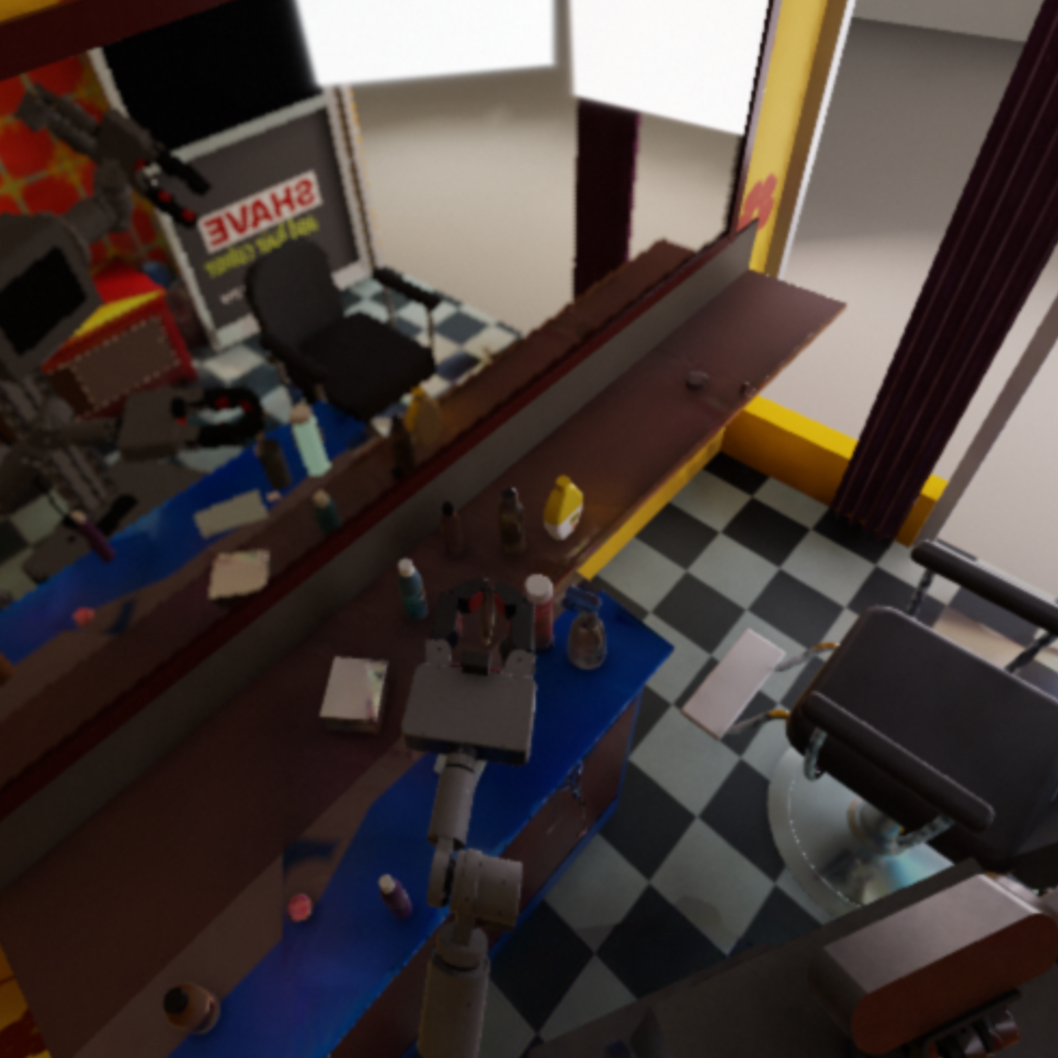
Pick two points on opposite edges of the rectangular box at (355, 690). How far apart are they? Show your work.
True span: about 12.9 cm
Endpoints: (348, 731), (362, 658)
Span in pixels = sqrt((362 - 348)^2 + (731 - 658)^2) = 74 px
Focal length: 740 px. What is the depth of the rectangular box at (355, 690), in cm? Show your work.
Distance = focal length * true span / span in pixels = 740 * 12.9 / 74 = 129.0 cm
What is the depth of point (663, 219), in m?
1.712
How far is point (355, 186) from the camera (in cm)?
105.0
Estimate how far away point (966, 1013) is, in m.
0.463
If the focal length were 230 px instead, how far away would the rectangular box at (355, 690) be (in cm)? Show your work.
Distance = focal length * true span / span in pixels = 230 * 12.9 / 74 = 40.1 cm
